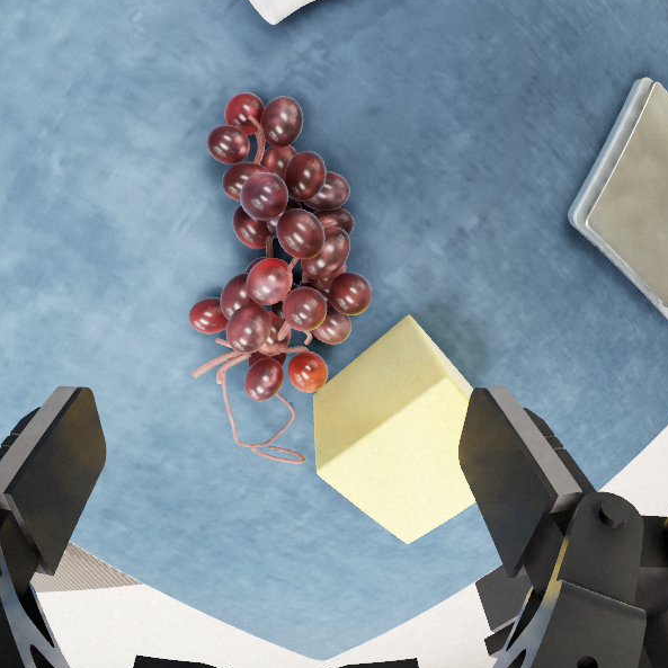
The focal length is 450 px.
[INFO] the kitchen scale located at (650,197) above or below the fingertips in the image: above
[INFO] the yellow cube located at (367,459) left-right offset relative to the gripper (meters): right 0.03
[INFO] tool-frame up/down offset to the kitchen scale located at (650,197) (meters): up 0.05
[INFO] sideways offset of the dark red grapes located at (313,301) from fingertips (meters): right 0.01
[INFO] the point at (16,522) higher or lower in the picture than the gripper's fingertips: lower
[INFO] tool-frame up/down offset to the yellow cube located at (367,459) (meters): down 0.06
